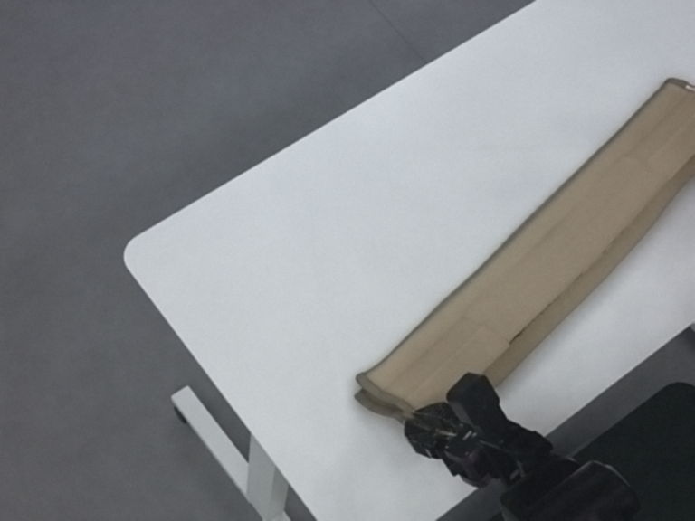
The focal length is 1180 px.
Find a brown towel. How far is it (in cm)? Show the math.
Position in the image: (531, 264)
Edges: (515, 231), (582, 301)
Size in pixels = sqrt((582 - 515)^2 + (301 - 231)^2) = 97 px
Physical size: about 15.1 cm
Depth = focal length * physical size / size in pixels = 1180 * 15.1 / 97 = 183.7 cm
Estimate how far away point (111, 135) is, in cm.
279.2
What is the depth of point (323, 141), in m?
1.880
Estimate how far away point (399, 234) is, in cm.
181.6
